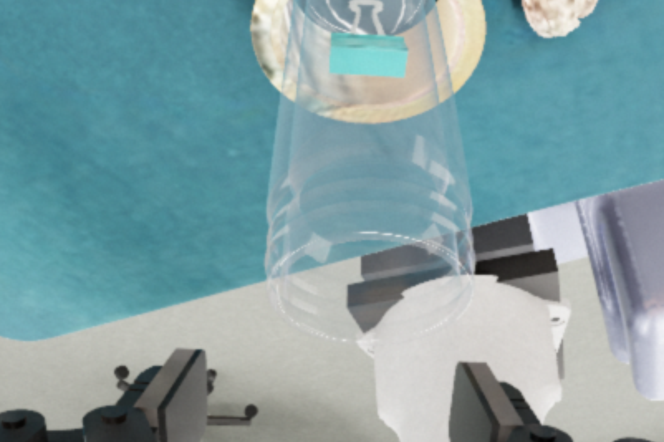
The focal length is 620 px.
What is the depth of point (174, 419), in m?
0.122
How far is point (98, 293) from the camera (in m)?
0.532
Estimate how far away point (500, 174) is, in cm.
39.4
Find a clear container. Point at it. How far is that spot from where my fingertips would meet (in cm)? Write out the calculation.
Where the fingertips would meet: at (329, 394), depth ≈ 15.2 cm
Clear container: at (348, 128), depth ≈ 17.4 cm
Forward = object depth - fingertip depth = 17.4 - 15.2 = 2.2 cm
Right of the fingertips ≈ 0.6 cm
Down from the fingertips ≈ -7.3 cm
Total distance = √(forward² + right² + down²) = √(2.2² + 0.6² + (-7.3)²) = 7.6 cm
